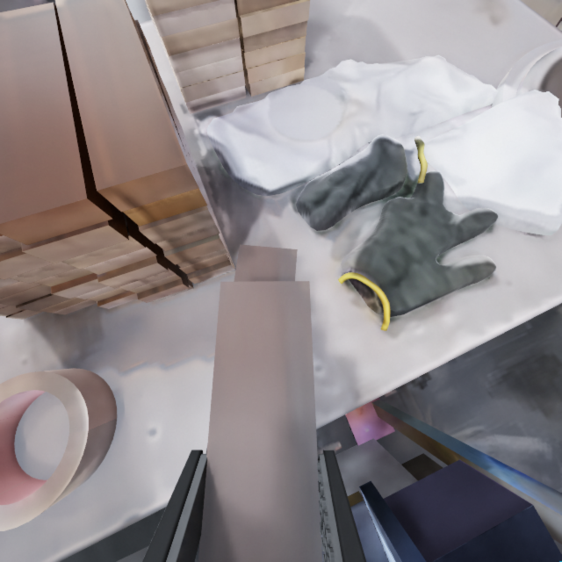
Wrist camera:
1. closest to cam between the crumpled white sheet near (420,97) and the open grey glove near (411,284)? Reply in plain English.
In the comparison between the crumpled white sheet near (420,97) and the open grey glove near (411,284), the closer to the camera is the open grey glove.
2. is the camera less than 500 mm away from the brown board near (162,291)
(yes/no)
Yes.
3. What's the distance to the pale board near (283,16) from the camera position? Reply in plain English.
Relative to the camera, the pale board near (283,16) sits at a depth of 272 mm.
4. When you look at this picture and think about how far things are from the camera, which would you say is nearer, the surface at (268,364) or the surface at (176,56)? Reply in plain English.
For the surface at (268,364) versus the surface at (176,56), closer to the camera is the surface at (268,364).
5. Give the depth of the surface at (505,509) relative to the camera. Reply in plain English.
The surface at (505,509) has a depth from the camera of 160 mm.
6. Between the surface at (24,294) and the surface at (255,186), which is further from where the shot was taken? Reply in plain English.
As for the surface at (255,186) and the surface at (24,294), the farther away is the surface at (255,186).
